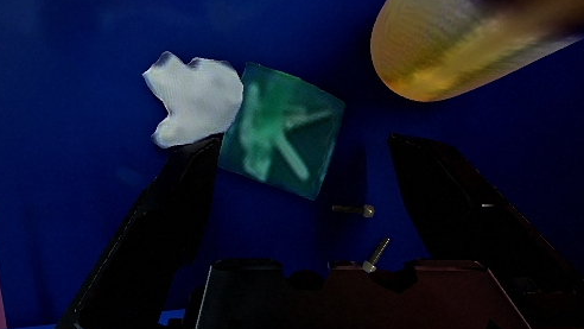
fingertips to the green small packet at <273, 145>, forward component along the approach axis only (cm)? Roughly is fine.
It's 1 cm.
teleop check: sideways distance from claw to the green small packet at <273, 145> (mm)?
Just about 12 mm to the left.
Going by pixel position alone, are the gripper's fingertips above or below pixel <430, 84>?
The gripper's fingertips appear below pixel <430, 84> in the image.
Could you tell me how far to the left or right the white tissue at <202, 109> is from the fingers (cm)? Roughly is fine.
5 cm to the left, more or less.
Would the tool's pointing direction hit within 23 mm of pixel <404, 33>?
no
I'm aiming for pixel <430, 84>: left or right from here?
That's right.
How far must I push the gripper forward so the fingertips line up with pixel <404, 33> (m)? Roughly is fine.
About 0.01 m along the axis.
